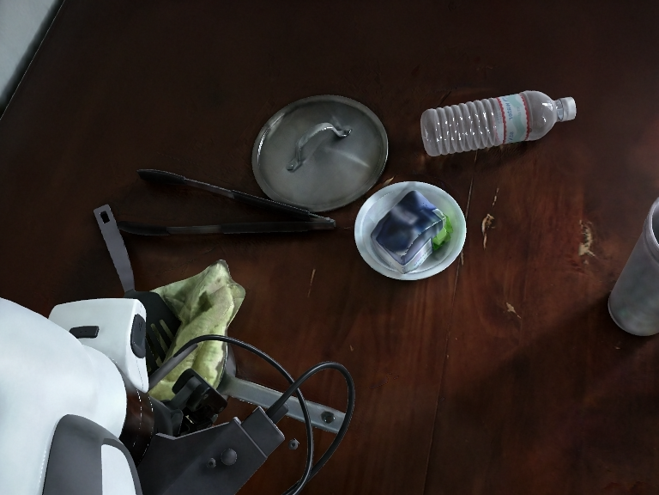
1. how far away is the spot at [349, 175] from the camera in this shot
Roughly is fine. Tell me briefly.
It's 87 centimeters away.
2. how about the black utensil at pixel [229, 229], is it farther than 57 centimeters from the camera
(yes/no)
yes
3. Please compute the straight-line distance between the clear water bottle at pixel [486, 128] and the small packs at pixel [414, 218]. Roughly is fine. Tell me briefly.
Roughly 17 centimeters in a straight line.
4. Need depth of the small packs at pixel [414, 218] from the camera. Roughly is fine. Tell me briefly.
Depth: 75 centimeters.
